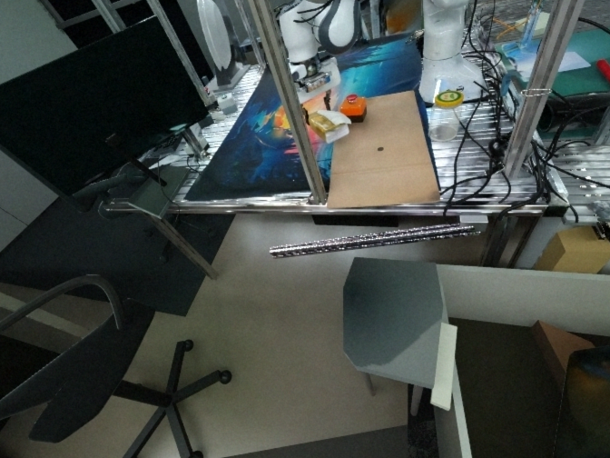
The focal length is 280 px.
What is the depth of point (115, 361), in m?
0.855
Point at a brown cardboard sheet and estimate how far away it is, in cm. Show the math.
Location: (401, 154)
Endpoints: (333, 152), (427, 146)
Apparent size = sqrt((427 - 333)^2 + (152 - 146)^2) = 94 px
Actual size ≈ 28.6 cm
Distance = focal length * actual size / apparent size = 280 * 28.6 / 94 = 85.2 cm
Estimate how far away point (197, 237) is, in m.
1.935
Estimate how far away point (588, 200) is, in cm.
64.4
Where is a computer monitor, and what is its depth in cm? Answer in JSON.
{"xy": [143, 80], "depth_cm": 84.3}
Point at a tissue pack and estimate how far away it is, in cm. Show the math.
Location: (329, 133)
Endpoints: (313, 131), (345, 115)
Apparent size = sqrt((345 - 313)^2 + (131 - 115)^2) = 36 px
Actual size ≈ 11.6 cm
Distance = focal length * actual size / apparent size = 280 * 11.6 / 36 = 90.2 cm
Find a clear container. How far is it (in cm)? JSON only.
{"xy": [444, 131], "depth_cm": 81.2}
